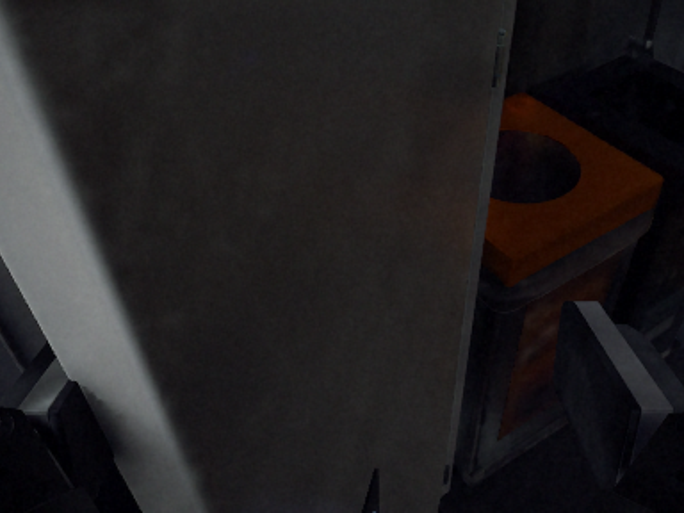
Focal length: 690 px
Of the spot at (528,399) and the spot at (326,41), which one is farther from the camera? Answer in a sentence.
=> That's the spot at (528,399).
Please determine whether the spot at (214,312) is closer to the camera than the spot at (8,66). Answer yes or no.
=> no
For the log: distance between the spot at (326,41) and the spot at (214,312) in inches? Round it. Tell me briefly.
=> About 3 inches, straight-line.
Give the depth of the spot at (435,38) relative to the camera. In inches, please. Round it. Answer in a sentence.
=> That's 12 inches.
